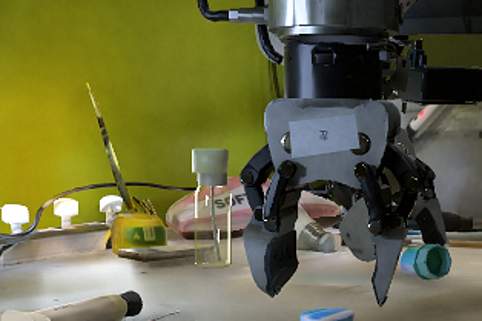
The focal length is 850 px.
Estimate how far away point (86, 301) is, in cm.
50.1
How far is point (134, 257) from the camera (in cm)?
75.7
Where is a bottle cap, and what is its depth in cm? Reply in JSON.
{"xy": [211, 160], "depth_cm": 70.8}
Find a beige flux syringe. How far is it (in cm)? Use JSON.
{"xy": [88, 312], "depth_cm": 49.5}
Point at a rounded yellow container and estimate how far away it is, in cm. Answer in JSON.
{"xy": [132, 231], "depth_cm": 80.0}
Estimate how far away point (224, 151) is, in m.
0.716
